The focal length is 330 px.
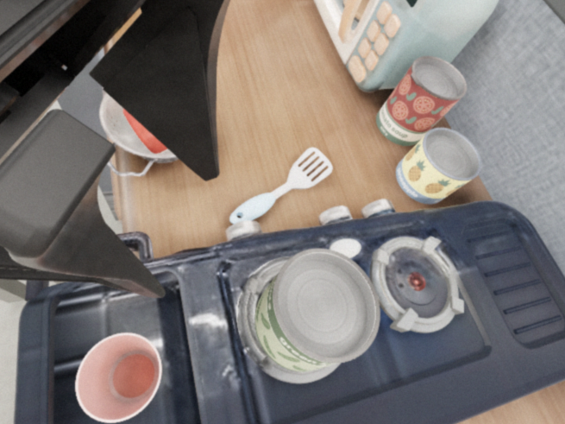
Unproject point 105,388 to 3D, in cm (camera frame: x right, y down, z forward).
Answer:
(-11.4, 11.3, 21.0)

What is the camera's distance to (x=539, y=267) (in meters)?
0.315

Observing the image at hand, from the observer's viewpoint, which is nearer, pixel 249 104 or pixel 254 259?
pixel 254 259

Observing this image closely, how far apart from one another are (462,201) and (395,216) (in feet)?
0.449

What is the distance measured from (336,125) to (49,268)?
36.4cm

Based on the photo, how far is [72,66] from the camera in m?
0.093

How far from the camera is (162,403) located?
0.220m

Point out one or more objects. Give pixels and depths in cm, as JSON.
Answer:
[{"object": "white slotted spatula", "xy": [297, 177], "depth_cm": 34.3}, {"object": "pink cup", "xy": [120, 371], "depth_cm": 22.1}, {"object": "red tomato soup can", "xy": [402, 115], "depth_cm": 37.1}]

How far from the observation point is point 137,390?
0.219 meters

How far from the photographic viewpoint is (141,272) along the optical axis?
0.393 ft

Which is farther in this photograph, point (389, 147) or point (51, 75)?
point (389, 147)

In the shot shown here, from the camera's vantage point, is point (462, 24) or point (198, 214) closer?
point (198, 214)

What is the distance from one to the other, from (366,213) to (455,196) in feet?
0.455

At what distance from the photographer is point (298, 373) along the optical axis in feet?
0.721

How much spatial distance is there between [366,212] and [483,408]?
0.169 meters

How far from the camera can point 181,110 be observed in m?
0.150

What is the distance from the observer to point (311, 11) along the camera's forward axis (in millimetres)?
480

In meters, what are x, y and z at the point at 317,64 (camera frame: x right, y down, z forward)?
(0.046, -0.193, 0.433)
